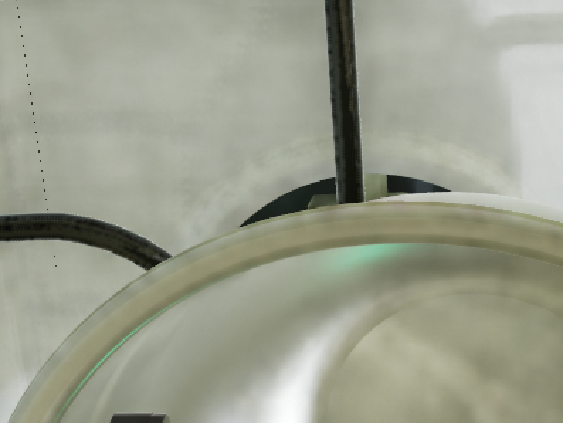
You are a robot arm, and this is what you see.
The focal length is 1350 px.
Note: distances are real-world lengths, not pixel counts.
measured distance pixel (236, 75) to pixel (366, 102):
35 millimetres
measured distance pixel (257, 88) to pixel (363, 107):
29 millimetres
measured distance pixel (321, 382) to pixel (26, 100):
111 millimetres
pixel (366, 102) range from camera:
360 millimetres
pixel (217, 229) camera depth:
371 millimetres
